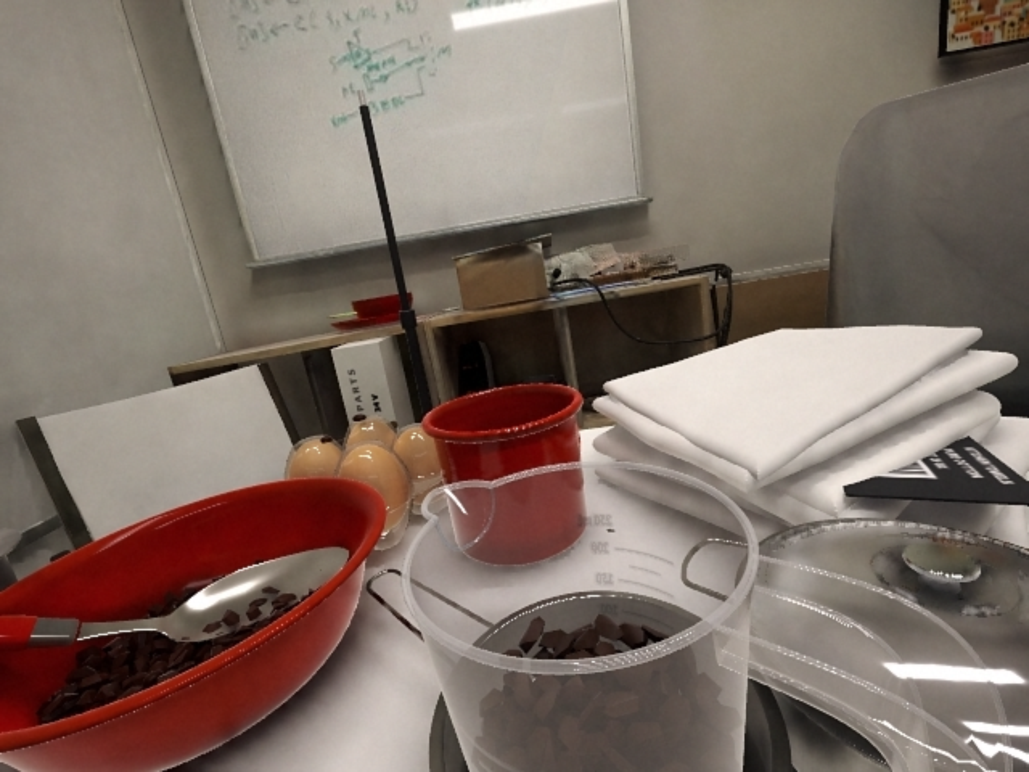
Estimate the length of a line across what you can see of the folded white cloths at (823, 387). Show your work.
Real size ≈ 15.8 cm
Edge pixels: (678, 432), (977, 340)
Apparent size = √((977 - 678)² + (432 - 340)²) = 313 px
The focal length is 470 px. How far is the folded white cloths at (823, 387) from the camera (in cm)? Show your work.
Distance from the camera = focal length × real size / apparent size = 470 × 15.8 / 313 = 23.7 cm
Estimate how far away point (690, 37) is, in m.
1.306
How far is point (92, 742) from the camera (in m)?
0.136
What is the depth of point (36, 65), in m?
1.008
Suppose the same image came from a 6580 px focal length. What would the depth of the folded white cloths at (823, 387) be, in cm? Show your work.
Distance from the camera = focal length × real size / apparent size = 6580 × 15.8 / 313 = 332.2 cm
